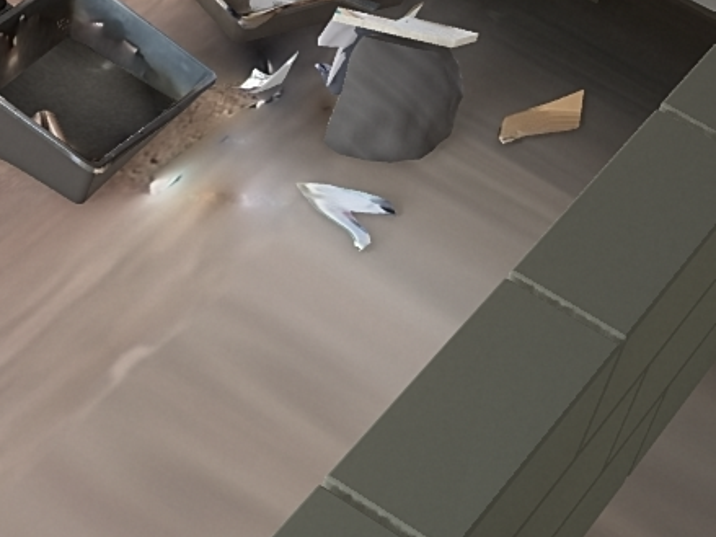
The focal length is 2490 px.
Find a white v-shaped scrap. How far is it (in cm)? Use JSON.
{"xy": [341, 201], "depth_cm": 369.3}
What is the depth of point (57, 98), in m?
3.739
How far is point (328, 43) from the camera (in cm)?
372.1
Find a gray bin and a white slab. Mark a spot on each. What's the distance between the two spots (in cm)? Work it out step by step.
Gray bin: pixel (93, 33), depth ≈ 384.3 cm
White slab: pixel (415, 31), depth ≈ 371.9 cm
Offset across the image ≈ 48.6 cm
Depth offset = 384.3 - 371.9 = 12.4 cm
Total distance = √(offset across the image² + depth offset²) = √(48.6² + 12.4²) = 50.2 cm
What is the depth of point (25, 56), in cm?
376.9
